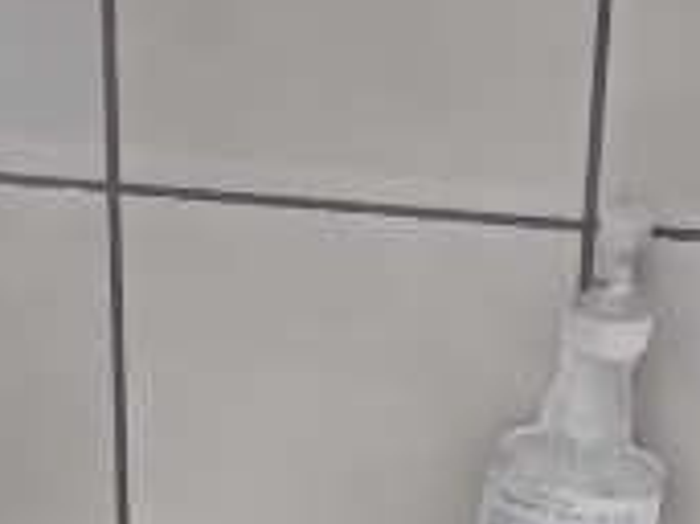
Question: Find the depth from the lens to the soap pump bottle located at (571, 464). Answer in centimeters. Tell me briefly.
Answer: I'd say 80.0 cm.

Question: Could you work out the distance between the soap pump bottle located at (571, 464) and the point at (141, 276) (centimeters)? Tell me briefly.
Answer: Estimated: 20.4 cm.

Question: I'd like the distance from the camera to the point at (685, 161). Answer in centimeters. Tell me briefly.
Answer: Around 80.1 cm.

